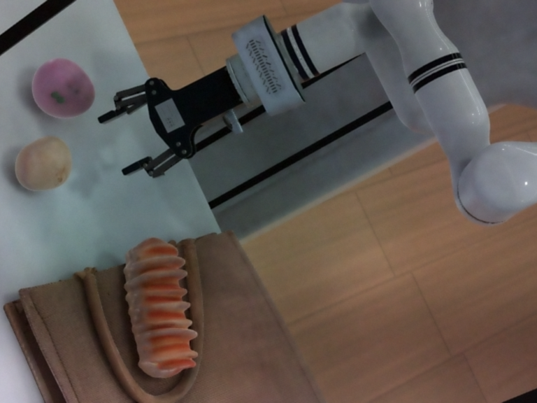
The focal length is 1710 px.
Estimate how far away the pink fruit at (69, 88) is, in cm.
184.8
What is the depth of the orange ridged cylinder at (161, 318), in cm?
177.1
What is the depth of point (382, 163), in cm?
212.3
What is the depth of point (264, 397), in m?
1.876
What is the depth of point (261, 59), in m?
1.669
